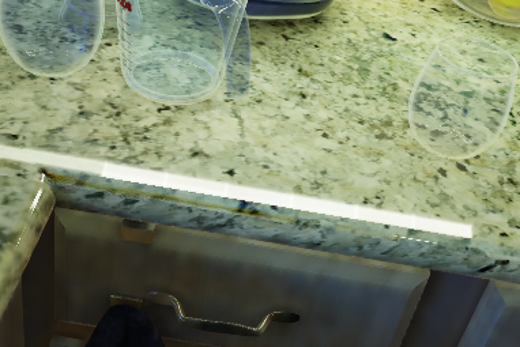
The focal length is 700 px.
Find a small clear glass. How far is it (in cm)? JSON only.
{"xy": [451, 86], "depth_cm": 56.1}
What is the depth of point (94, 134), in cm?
55.8
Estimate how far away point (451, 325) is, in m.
0.628
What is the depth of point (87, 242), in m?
0.576
